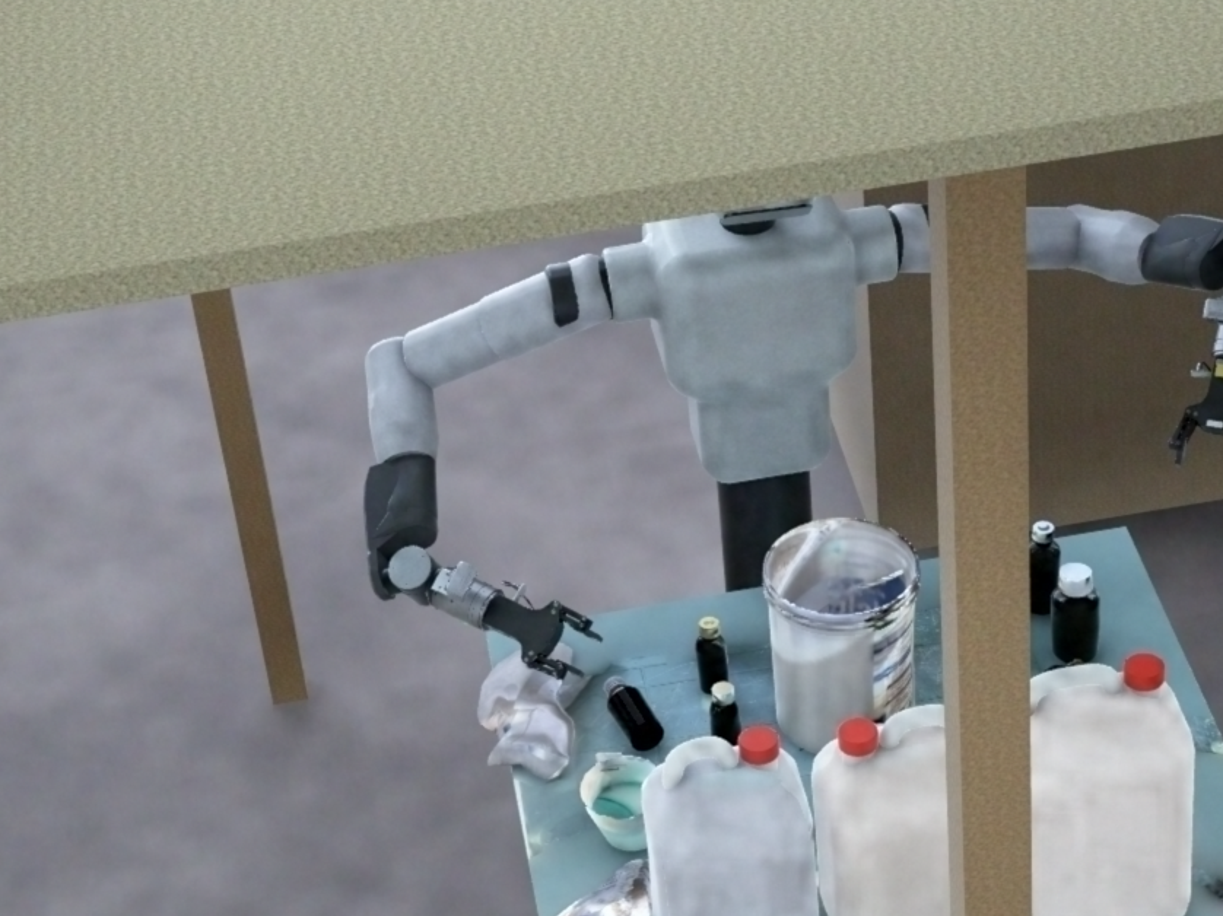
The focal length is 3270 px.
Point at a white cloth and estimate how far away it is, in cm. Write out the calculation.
Location: (518, 719)
Edge pixels: (481, 726), (561, 708)
Apparent size = √((561 − 481)² + (726 − 708)²) = 82 px
Physical size ≈ 11.4 cm
Distance from the camera = focal length × physical size ÷ apparent size = 3270 × 11.4 ÷ 82 = 454.6 cm
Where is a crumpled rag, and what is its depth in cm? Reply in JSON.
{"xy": [616, 915], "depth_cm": 398.4}
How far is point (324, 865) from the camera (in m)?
5.230
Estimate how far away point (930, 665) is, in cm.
437.1
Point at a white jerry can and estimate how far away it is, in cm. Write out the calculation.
Location: (749, 837)
Edge pixels: (649, 866), (814, 850)
Apparent size = √((814 − 649)² + (866 − 850)²) = 166 px
Physical size ≈ 19.4 cm
Distance from the camera = focal length × physical size ÷ apparent size = 3270 × 19.4 ÷ 166 = 382.2 cm
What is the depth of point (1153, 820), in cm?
383.3
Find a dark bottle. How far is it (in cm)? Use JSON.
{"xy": [1066, 632], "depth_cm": 431.7}
